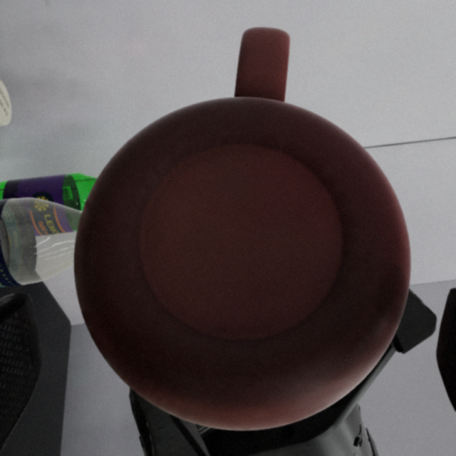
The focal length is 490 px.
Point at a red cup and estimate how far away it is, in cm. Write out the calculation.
Pixel: (179, 249)
Opposite edges: (120, 377), (364, 148)
Span in pixels = sqrt((364 - 120)^2 + (377 - 148)^2) = 335 px
Actual span: about 8.2 cm
Distance from the camera = focal length * actual span / span in pixels = 490 * 8.2 / 335 = 12.0 cm
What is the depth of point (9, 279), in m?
0.34
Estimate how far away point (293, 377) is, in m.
0.11
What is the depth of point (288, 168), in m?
0.12
